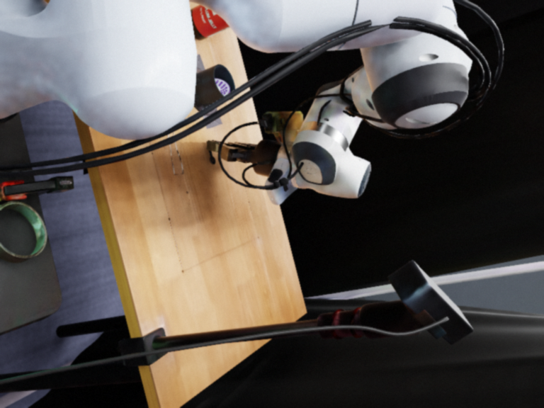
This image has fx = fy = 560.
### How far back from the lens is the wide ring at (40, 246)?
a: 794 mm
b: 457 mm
a

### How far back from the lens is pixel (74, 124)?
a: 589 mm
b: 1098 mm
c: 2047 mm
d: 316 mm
c

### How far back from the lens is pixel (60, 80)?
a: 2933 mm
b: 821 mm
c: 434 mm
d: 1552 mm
c

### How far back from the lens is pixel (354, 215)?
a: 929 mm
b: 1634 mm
b

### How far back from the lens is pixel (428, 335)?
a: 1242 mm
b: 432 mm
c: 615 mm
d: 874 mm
a

